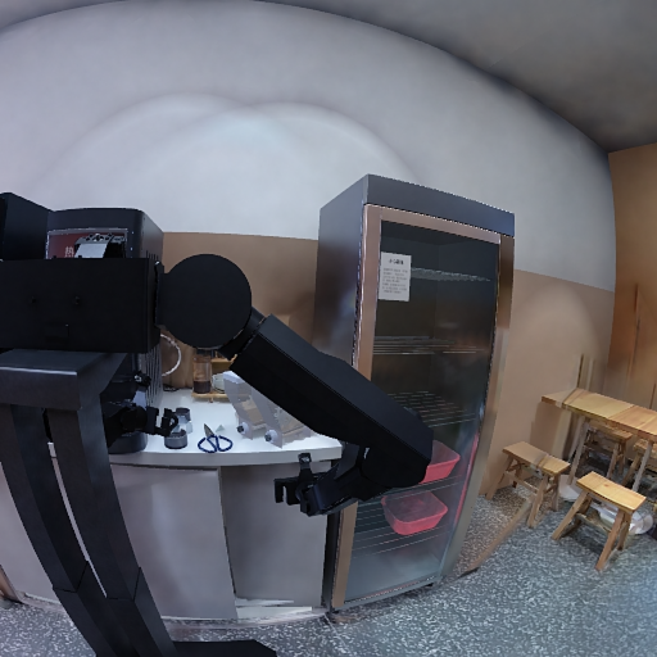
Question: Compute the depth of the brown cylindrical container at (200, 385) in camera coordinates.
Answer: ~123.9 centimetres

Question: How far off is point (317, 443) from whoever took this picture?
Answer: ~99.0 centimetres

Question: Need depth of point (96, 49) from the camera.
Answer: ~101.1 centimetres

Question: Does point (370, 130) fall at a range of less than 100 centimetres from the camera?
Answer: No

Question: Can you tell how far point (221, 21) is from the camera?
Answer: ~118.8 centimetres

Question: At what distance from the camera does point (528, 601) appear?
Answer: ~103.9 centimetres

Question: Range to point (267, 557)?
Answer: ~101.7 centimetres

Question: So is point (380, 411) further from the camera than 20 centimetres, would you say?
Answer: Yes

